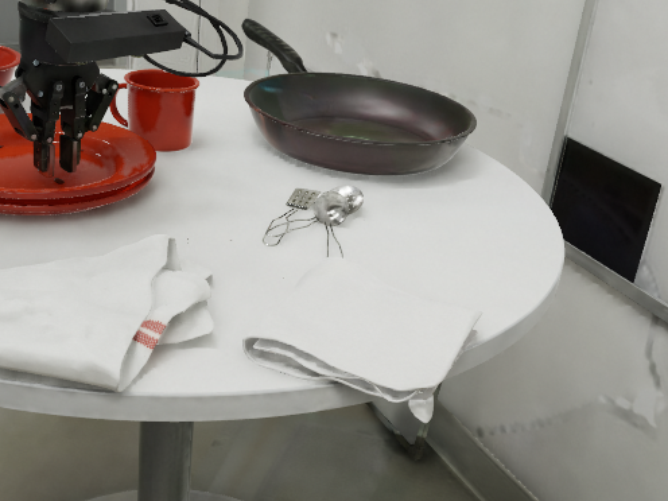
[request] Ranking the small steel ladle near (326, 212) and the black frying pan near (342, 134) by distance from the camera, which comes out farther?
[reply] black frying pan
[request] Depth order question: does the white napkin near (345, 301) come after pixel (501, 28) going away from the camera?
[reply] nope
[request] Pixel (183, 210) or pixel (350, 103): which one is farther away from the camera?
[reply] pixel (350, 103)
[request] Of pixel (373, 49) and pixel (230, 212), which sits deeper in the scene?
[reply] pixel (373, 49)
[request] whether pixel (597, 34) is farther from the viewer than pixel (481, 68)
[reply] nope
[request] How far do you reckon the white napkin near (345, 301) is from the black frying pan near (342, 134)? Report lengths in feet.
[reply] 1.8
